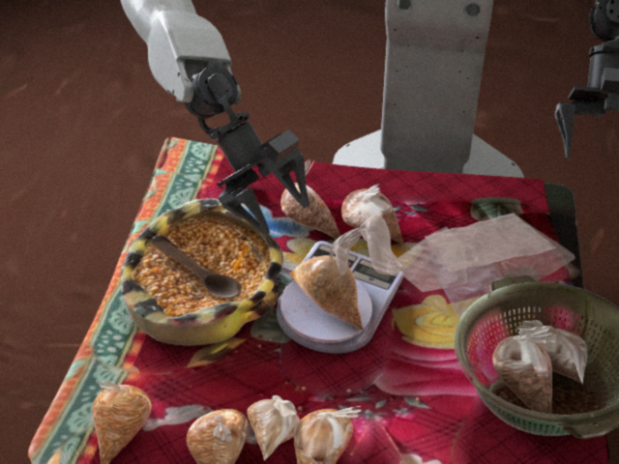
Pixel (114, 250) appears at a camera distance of 8.4 feet.
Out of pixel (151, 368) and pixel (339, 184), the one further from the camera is pixel (339, 184).
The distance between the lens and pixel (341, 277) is 4.4 feet.
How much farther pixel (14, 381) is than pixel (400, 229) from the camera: 2.1 feet.
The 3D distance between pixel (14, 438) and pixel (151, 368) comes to 3.1 feet.
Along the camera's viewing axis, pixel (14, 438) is 6.9 feet out.
